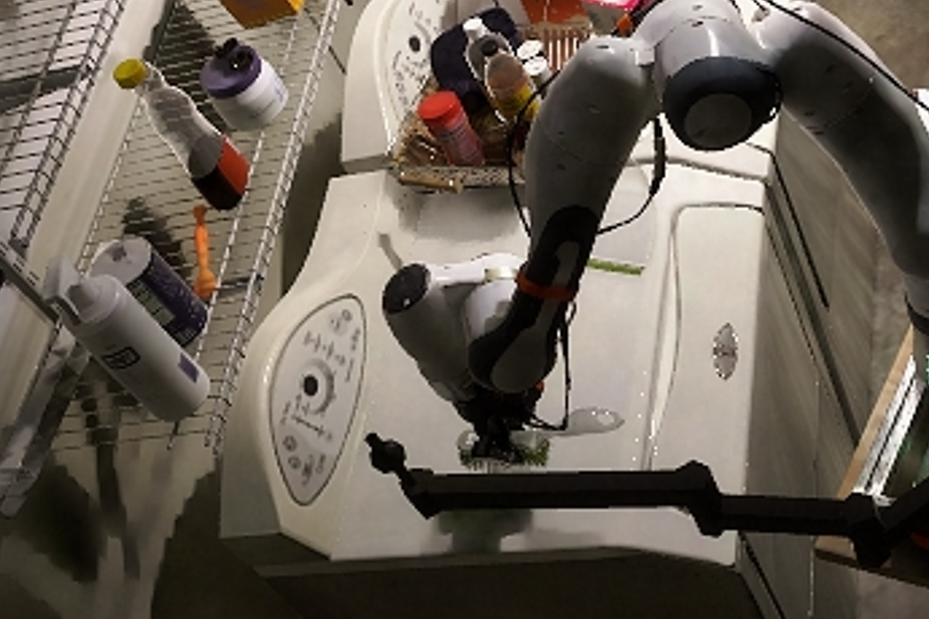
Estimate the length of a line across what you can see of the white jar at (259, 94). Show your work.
Actual size ≈ 9.9 cm
Opposite edges: (223, 118), (281, 81)
Size in the image = sqrt((281 - 223)^2 + (118 - 81)^2) = 69 px
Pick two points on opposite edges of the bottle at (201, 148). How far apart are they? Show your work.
Actual size ≈ 24.2 cm
Opposite edges: (135, 59), (241, 201)
Size in the image = sqrt((241 - 135)^2 + (201 - 59)^2) = 177 px
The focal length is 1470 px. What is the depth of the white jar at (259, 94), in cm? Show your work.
Distance = focal length * actual size / size in the image = 1470 * 9.9 / 69 = 210.9 cm
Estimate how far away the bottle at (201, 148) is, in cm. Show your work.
Distance = focal length * actual size / size in the image = 1470 * 24.2 / 177 = 201.0 cm
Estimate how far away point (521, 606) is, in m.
2.069
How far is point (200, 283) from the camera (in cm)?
195.1
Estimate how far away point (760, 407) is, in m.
2.132
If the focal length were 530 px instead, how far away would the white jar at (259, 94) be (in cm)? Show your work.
Distance = focal length * actual size / size in the image = 530 * 9.9 / 69 = 76.0 cm
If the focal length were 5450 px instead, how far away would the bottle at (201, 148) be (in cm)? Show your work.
Distance = focal length * actual size / size in the image = 5450 * 24.2 / 177 = 745.1 cm
